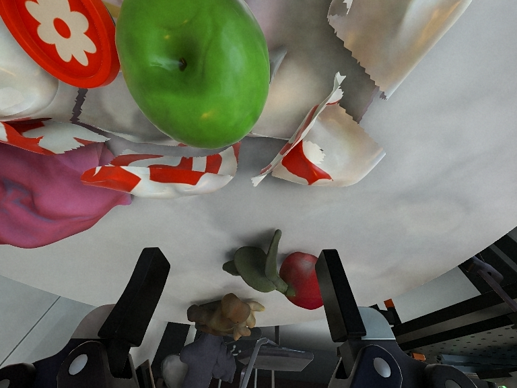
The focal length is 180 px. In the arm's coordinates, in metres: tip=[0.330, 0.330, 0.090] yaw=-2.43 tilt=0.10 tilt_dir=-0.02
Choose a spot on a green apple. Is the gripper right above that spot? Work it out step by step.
Green apple: pixel (161, 57)
Where the gripper would land: (256, 158)
Offset right in the picture ≈ -0.034 m
Offset up in the picture ≈ 0.088 m
Picture right, in the arm's axes = (cos(yaw), sin(yaw)) = (cos(-2.43), sin(-2.43)) = (-0.757, -0.653)
Picture up, in the arm's axes = (-sin(yaw), cos(yaw)) = (0.653, -0.757)
Move = offset right × picture right + offset up × picture up = -0.034 × (-0.757, -0.653) + 0.088 × (0.653, -0.757) = (0.083, -0.044) m
Goal = tip + move = (0.330, 0.330) + (0.083, -0.044) = (0.413, 0.286) m
Length of the move = √(0.083² + (-0.044)²) = 0.094 m
Lined up (within 0.02 m)? 0.094 ≥ 0.02, so no
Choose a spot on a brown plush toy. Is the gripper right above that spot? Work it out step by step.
Brown plush toy: pixel (211, 317)
Where the gripper would land: (256, 158)
Offset right in the picture ≈ -0.096 m
Offset up in the picture ≈ -0.357 m
Picture right, in the arm's axes = (cos(yaw), sin(yaw)) = (cos(-2.43), sin(-2.43)) = (-0.757, -0.653)
Picture up, in the arm's axes = (-sin(yaw), cos(yaw)) = (0.653, -0.757)
Move = offset right × picture right + offset up × picture up = -0.096 × (-0.757, -0.653) + (-0.357) × (0.653, -0.757) = (-0.160, 0.333) m
Goal = tip + move = (0.330, 0.330) + (-0.160, 0.333) = (0.170, 0.663) m
Length of the move = √((-0.160)² + 0.333²) = 0.369 m
Lined up (within 0.02 m)? 0.369 ≥ 0.02, so no
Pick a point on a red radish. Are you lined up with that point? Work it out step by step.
Red radish: pixel (293, 269)
Where the gripper would land: (256, 158)
Offset right in the picture ≈ 0.054 m
Offset up in the picture ≈ -0.151 m
Picture right, in the arm's axes = (cos(yaw), sin(yaw)) = (cos(-2.43), sin(-2.43)) = (-0.757, -0.653)
Picture up, in the arm's axes = (-sin(yaw), cos(yaw)) = (0.653, -0.757)
Move = offset right × picture right + offset up × picture up = 0.054 × (-0.757, -0.653) + (-0.151) × (0.653, -0.757) = (-0.139, 0.079) m
Goal = tip + move = (0.330, 0.330) + (-0.139, 0.079) = (0.191, 0.409) m
Length of the move = √((-0.139)² + 0.079²) = 0.160 m
Lined up (within 0.02 m)? 0.160 ≥ 0.02, so no
